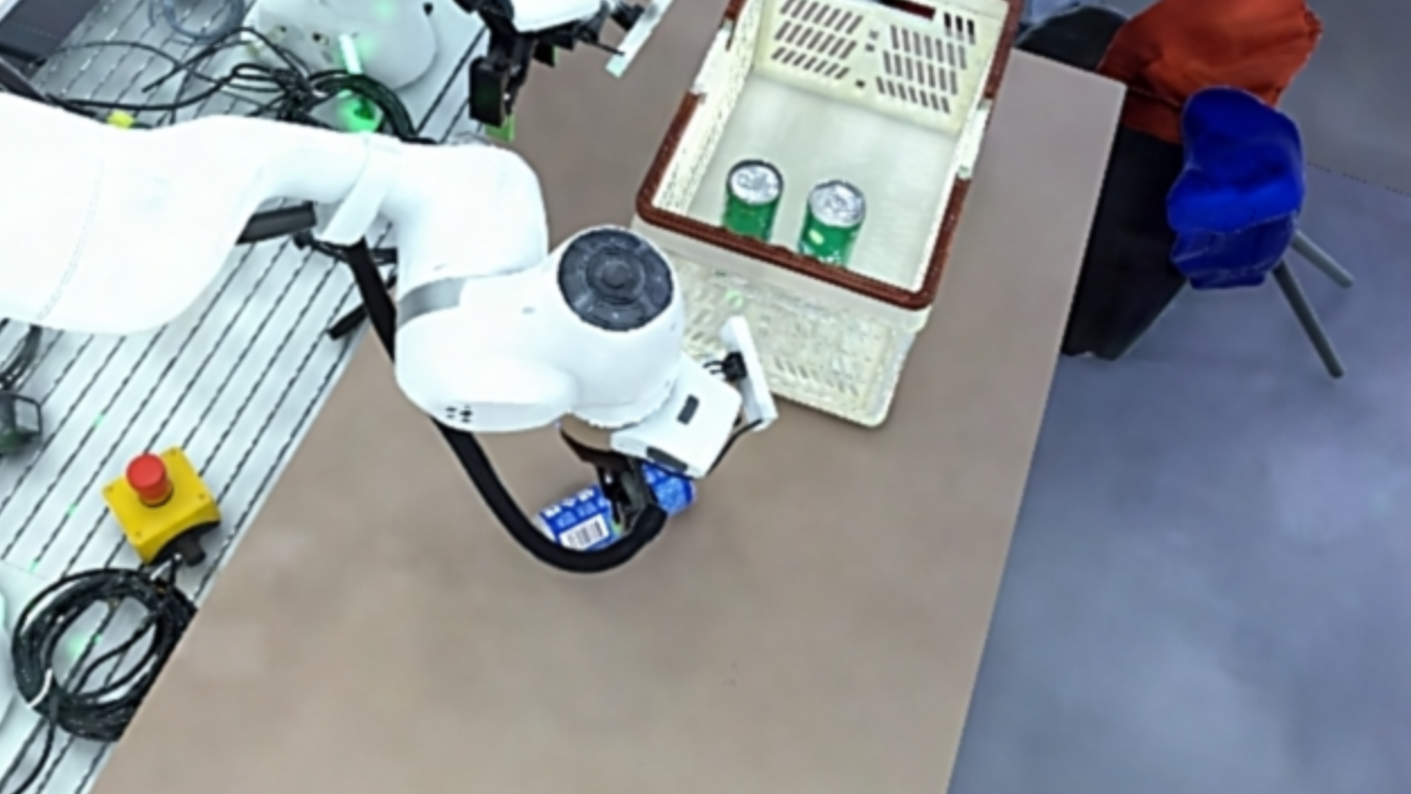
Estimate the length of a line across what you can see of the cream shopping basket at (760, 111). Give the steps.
Physical size: about 25.3 cm
Edges: (674, 116), (960, 212)
Size in pixels = sqrt((960 - 674)^2 + (212 - 116)^2) = 302 px
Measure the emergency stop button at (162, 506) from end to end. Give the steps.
Physical size: about 11.7 cm
Edges: (131, 460), (200, 563)
Size in pixels = sqrt((200 - 131)^2 + (563 - 460)^2) = 124 px
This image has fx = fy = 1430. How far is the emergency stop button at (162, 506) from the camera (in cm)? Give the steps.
Distance from the camera = focal length * physical size / size in pixels = 1430 * 11.7 / 124 = 134.9 cm
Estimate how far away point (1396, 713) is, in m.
2.100
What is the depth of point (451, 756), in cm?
110.6
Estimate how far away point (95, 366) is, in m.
1.431
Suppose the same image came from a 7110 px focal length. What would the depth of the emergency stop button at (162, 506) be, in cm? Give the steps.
Distance from the camera = focal length * physical size / size in pixels = 7110 * 11.7 / 124 = 670.9 cm
